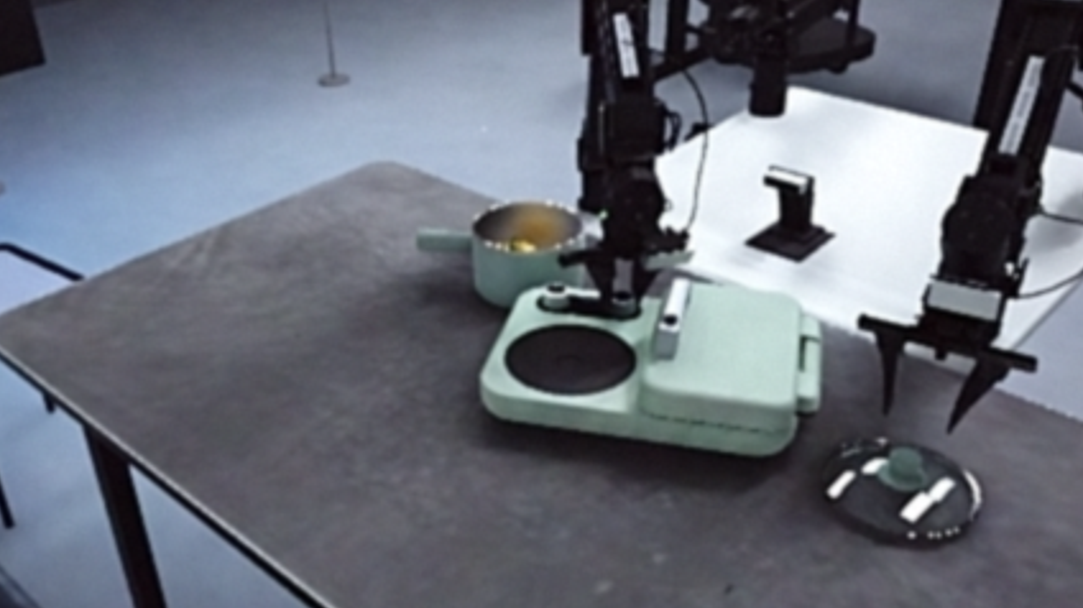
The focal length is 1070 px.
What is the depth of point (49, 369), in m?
1.395
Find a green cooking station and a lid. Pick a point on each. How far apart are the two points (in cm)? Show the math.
Green cooking station: at (744, 356), depth ≈ 119.9 cm
Lid: at (933, 486), depth ≈ 110.3 cm
Difference in the image plane ≈ 21.7 cm
Depth difference = 119.9 - 110.3 = 9.6 cm
Straight-line distance = √(difference in the image plane² + depth difference²) = √(21.7² + 9.6²) = 23.7 cm
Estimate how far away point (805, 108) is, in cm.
201.0
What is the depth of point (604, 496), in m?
1.144
